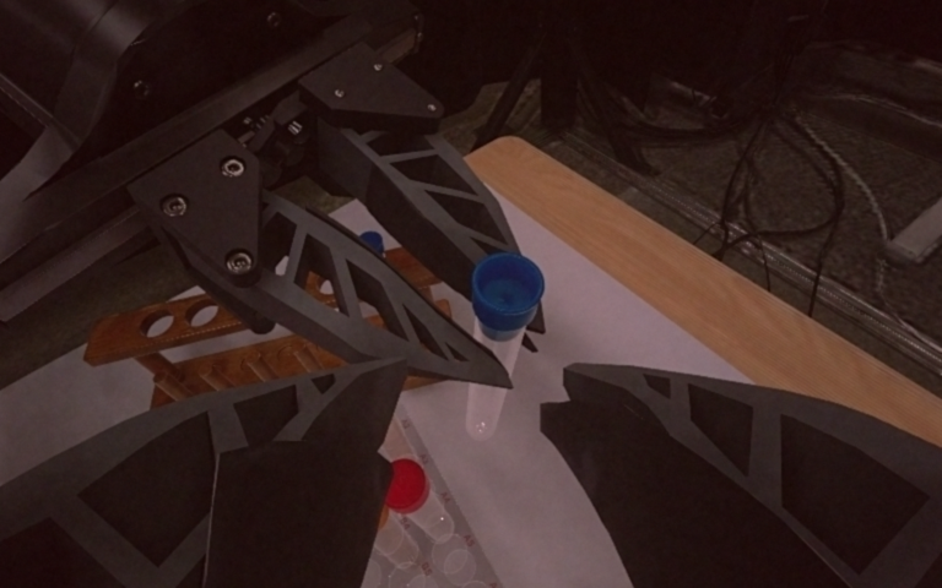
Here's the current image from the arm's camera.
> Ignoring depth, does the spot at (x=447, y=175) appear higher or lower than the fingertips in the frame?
higher
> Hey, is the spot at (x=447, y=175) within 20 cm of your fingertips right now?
yes
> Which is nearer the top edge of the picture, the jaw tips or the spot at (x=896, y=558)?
the jaw tips
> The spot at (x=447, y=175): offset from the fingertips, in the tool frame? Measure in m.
left: 0.01 m, up: 0.04 m, forward: 0.06 m
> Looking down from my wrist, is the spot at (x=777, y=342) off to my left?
no
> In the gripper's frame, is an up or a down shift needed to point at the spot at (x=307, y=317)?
up
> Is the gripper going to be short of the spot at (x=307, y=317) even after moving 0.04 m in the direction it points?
no
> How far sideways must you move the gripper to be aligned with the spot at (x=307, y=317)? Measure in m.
left: 0.04 m
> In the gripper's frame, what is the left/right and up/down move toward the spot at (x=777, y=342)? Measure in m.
right: 0.24 m, down: 0.09 m
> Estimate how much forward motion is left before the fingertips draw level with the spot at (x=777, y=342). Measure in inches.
11 in
